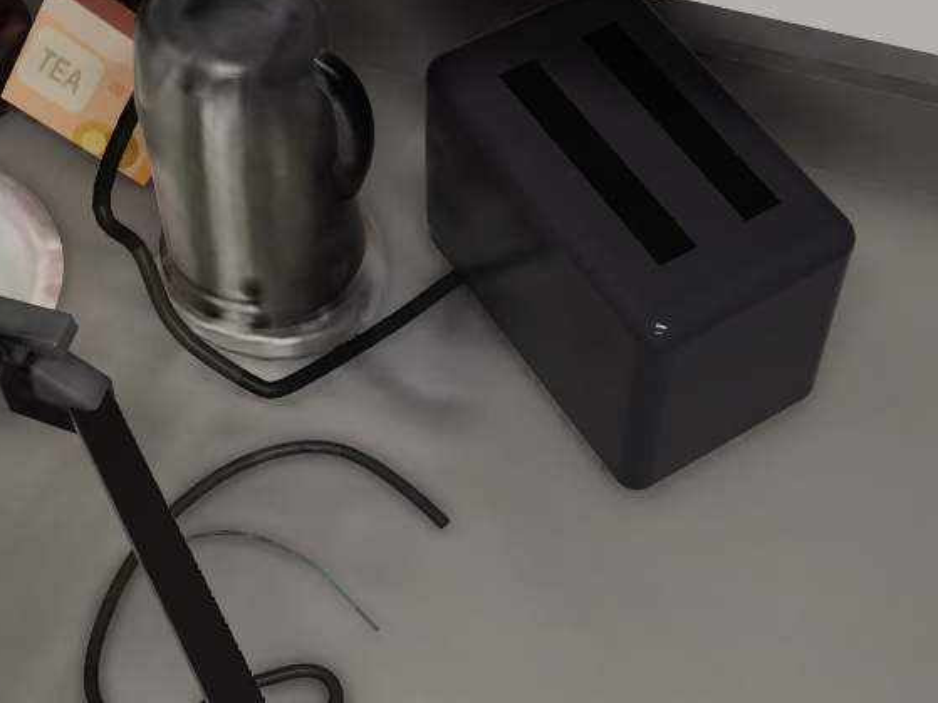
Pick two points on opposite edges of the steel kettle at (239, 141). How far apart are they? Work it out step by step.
Real size ≈ 14.9 cm
Endpoints: (149, 161), (372, 112)
Apparent size = √((372 − 149)² + (161 − 112)²) = 228 px
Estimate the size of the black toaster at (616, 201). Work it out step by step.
Real size ≈ 32.0 cm
Endpoints: (486, 32), (780, 412)
Apparent size = √((780 − 486)² + (412 − 32)²) = 480 px
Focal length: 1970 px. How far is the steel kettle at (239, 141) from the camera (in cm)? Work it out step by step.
Depth = focal length × real size / apparent size = 1970 × 14.9 / 228 = 128.7 cm
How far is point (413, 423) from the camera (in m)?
1.338
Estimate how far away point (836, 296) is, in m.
1.257
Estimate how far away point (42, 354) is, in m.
0.945
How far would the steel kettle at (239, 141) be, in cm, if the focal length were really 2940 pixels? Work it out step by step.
Depth = focal length × real size / apparent size = 2940 × 14.9 / 228 = 192.1 cm
